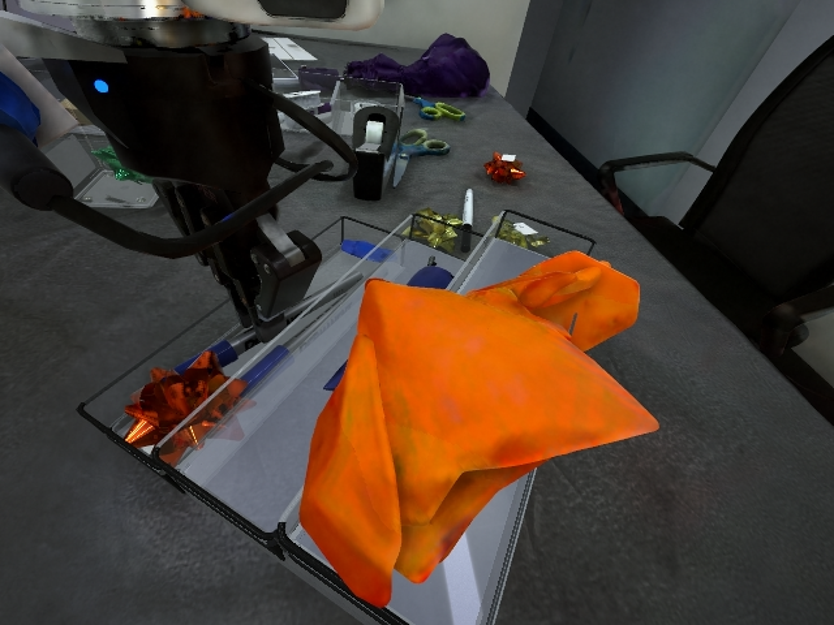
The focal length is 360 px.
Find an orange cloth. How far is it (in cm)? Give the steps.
Location: (409, 430)
Endpoints: (389, 281), (518, 479)
Span in pixels = sqrt((518 - 389)^2 + (479 - 281)^2) = 236 px
Actual span: about 8.5 cm
Depth = focal length * actual span / span in pixels = 360 * 8.5 / 236 = 13.0 cm
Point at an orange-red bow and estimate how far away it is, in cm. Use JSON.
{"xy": [501, 171], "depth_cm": 51.1}
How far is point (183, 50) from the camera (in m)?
0.161
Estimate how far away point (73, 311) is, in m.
0.287
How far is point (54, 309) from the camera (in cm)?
28.7
